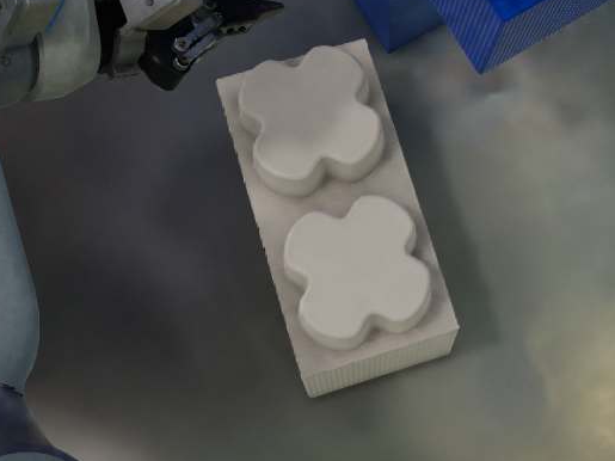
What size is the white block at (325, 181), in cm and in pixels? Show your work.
Physical size ~ 31.2 cm
Opposite edges: (286, 59), (387, 373)
Size in the image = sqrt((387 - 286)**2 + (373 - 59)**2) = 330 px
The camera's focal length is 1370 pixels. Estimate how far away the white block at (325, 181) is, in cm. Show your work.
Distance = focal length * physical size / size in the image = 1370 * 31.2 / 330 = 129.5 cm
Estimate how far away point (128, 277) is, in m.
1.386
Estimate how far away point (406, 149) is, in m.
1.450
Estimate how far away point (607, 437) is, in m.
1.375
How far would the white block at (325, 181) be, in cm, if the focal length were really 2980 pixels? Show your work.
Distance = focal length * physical size / size in the image = 2980 * 31.2 / 330 = 281.7 cm
